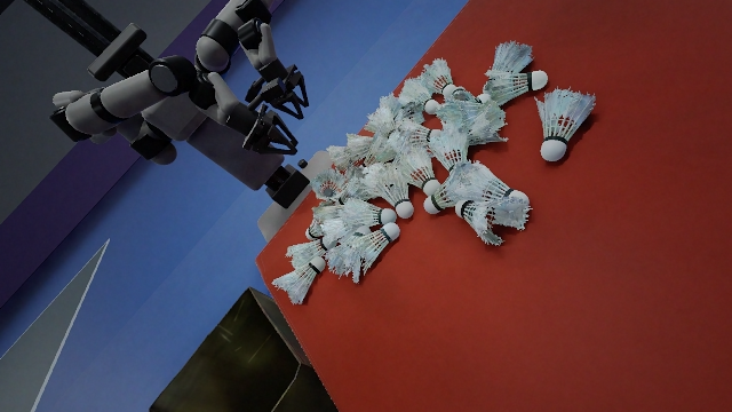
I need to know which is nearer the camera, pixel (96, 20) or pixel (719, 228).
pixel (719, 228)
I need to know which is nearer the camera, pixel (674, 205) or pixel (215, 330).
pixel (674, 205)
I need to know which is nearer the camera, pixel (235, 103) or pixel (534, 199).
pixel (534, 199)
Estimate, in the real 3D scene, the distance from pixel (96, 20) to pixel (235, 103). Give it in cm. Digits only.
64.4
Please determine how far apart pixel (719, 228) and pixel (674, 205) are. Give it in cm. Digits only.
3.5
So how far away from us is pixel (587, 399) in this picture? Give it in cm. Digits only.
24.7
